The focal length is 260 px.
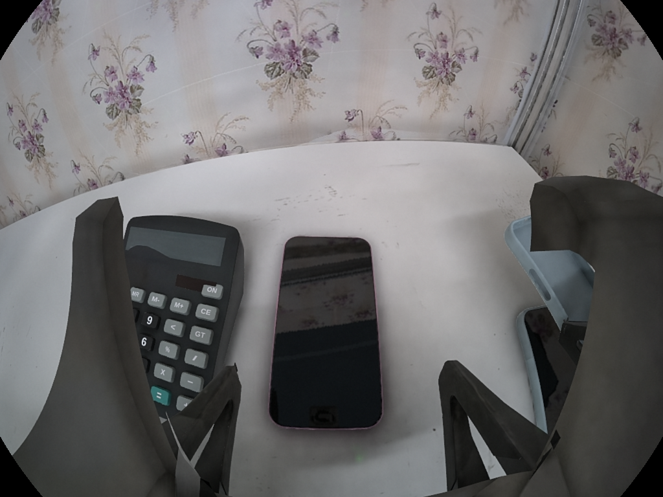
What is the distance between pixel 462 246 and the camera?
0.227 m

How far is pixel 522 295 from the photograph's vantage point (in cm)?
19.7

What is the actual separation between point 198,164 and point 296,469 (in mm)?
331

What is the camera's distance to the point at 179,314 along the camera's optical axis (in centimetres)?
15.7

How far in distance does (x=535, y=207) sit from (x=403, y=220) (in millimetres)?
238

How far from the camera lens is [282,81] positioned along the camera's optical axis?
0.281 metres

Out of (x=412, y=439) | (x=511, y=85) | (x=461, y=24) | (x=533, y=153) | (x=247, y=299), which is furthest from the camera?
(x=533, y=153)

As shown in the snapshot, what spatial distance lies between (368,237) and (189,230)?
0.148m

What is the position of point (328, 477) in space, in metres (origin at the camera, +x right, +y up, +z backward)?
(-0.002, -0.140, -0.118)

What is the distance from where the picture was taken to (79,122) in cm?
21.8

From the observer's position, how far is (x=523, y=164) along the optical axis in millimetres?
335

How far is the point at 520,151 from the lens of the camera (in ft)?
1.332

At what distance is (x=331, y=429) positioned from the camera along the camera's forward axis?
5.20 inches

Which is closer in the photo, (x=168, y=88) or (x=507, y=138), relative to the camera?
(x=168, y=88)

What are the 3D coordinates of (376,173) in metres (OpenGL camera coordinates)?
(0.051, 0.085, -0.285)

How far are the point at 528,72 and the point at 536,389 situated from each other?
478 mm

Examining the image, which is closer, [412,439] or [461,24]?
[412,439]

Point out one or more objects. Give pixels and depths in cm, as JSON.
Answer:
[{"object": "rounded rectangular slab", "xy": [524, 342], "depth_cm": 16.3}, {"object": "black phone", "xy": [312, 324], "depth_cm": 17.3}]
